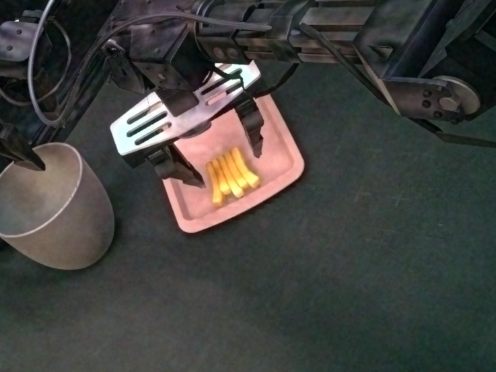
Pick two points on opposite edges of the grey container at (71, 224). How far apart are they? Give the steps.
Real span: about 14.7 cm
Edges: (8, 164), (100, 256)
Span in the image = sqrt((100 - 8)^2 + (256 - 164)^2) = 130 px
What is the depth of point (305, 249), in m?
0.711
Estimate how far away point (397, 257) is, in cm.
66.0
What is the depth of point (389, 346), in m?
0.615
